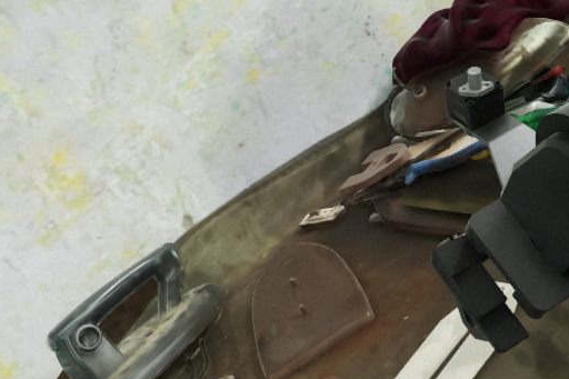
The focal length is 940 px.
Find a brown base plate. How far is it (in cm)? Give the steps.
Pixel: (308, 297)
Endpoints: (253, 330), (349, 269)
Size in the image = √((349 − 253)² + (330 − 269)²) = 114 px
True size ≈ 12.1 cm
Distance = focal length × true size / size in the image = 940 × 12.1 / 114 = 99.8 cm
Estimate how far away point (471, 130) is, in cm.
53.5
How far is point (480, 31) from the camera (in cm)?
104.9
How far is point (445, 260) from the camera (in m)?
0.515
